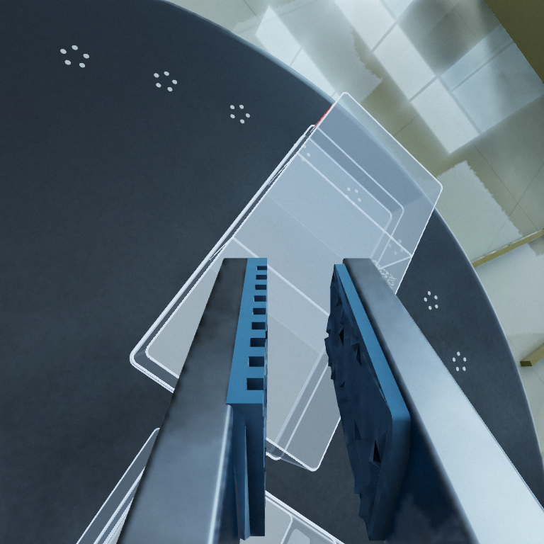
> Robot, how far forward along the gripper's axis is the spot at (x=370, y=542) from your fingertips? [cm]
6.5 centimetres
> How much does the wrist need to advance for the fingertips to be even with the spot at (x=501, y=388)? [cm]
17.0 centimetres
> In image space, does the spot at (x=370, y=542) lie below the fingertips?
Yes
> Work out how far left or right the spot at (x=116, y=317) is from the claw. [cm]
Left 9.0 centimetres
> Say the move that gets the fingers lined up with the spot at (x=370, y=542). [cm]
Right 5.5 centimetres, then down 20.8 centimetres
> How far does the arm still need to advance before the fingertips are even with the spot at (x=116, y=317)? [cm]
10.1 centimetres
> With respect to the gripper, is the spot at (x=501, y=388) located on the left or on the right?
Right
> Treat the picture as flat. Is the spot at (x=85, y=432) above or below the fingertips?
Below
